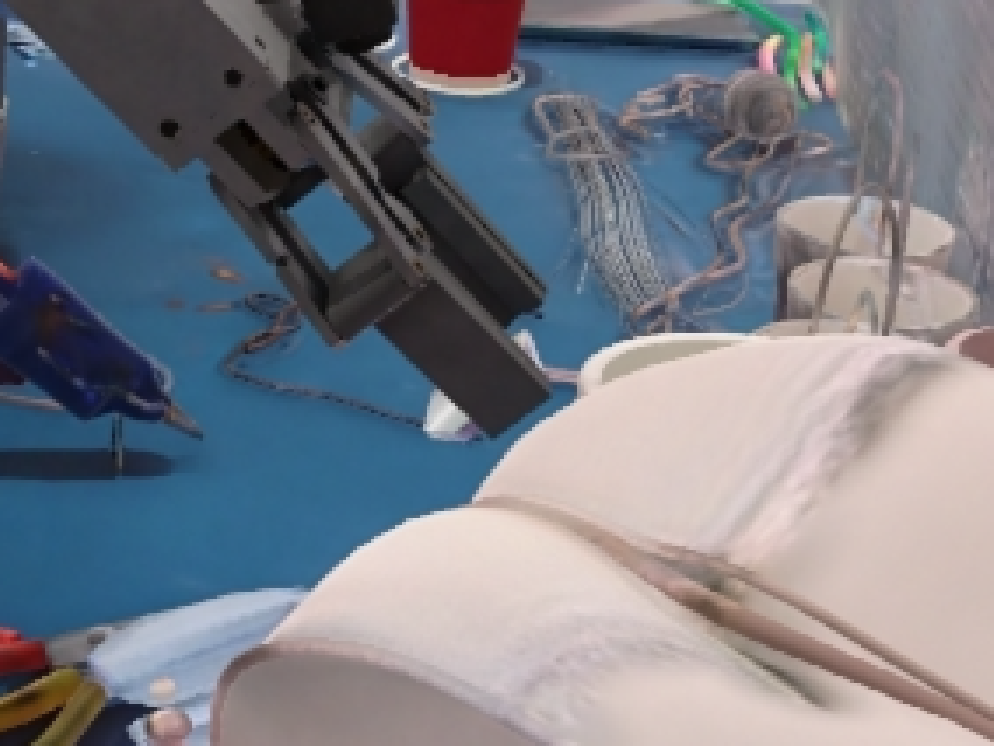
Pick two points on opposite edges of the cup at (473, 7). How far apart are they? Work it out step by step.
Physical size ≈ 6.2 cm
Edge pixels: (406, 7), (525, 7)
Size in pixels = 525 − 406 = 119 px
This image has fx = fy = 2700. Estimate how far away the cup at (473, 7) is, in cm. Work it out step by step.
Depth = focal length × physical size / size in pixels = 2700 × 6.2 / 119 = 140.7 cm
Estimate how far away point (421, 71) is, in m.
1.438
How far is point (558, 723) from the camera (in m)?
0.393
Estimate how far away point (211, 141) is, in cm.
71.5
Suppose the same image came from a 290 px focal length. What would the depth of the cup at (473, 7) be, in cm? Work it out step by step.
Depth = focal length × physical size / size in pixels = 290 × 6.2 / 119 = 15.1 cm
